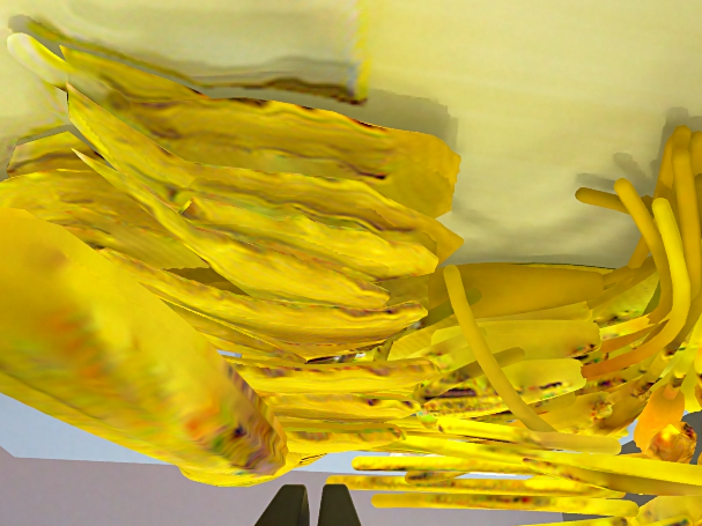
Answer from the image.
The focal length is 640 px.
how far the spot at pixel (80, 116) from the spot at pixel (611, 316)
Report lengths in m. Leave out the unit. 0.267
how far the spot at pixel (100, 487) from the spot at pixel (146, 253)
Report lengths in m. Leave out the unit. 1.299
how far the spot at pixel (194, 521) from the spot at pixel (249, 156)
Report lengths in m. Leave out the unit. 1.351
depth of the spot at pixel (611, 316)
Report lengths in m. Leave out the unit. 0.333
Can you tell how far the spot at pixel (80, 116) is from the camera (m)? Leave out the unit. 0.198
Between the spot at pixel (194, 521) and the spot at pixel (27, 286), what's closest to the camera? spot at pixel (27, 286)
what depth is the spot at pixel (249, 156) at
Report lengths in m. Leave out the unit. 0.220
